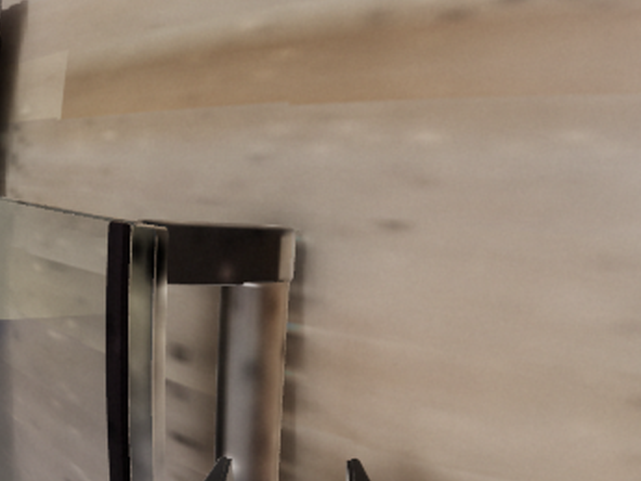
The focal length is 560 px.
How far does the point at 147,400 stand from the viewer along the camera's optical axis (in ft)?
0.463

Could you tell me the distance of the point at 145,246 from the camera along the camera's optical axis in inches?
5.46

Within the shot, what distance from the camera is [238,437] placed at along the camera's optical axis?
0.153 m

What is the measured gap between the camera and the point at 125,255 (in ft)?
0.467

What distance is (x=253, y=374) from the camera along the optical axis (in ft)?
0.497

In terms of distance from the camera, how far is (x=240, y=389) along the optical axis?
0.152 meters

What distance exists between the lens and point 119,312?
5.63 inches

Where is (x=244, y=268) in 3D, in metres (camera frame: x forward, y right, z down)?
(0.149, -0.020, 0.008)

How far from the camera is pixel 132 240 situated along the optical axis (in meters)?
0.142

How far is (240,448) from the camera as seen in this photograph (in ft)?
0.503
